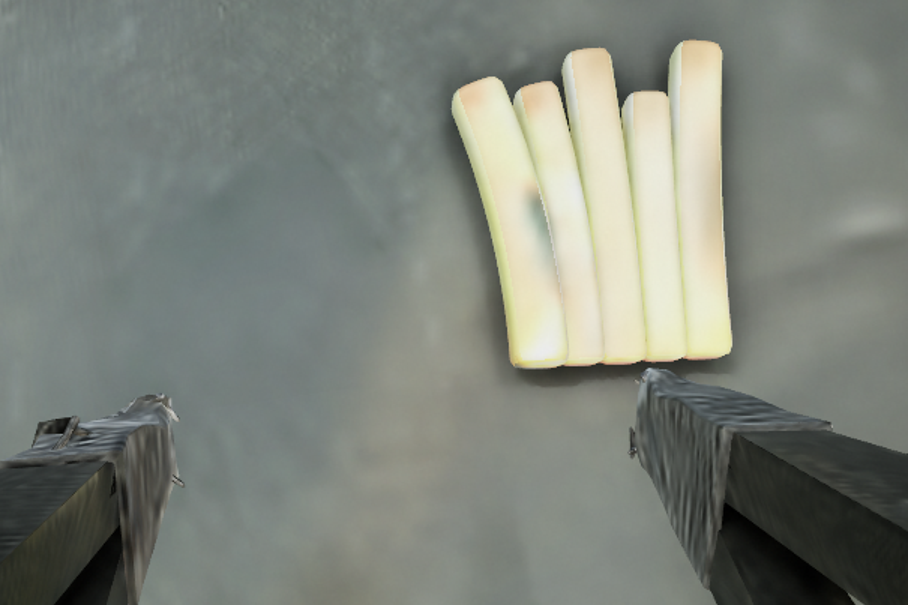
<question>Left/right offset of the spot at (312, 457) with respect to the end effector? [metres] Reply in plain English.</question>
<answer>For the spot at (312, 457): 0.014 metres to the left.</answer>
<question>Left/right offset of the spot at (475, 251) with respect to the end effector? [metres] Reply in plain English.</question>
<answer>For the spot at (475, 251): 0.021 metres to the right.</answer>
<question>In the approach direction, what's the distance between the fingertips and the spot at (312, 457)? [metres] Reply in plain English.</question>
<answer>0.039 metres from the fingertips.</answer>
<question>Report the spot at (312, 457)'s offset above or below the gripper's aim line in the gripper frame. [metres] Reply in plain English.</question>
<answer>0.040 metres down in the wrist view.</answer>
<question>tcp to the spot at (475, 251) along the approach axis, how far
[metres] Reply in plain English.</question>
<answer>0.065 metres ahead.</answer>
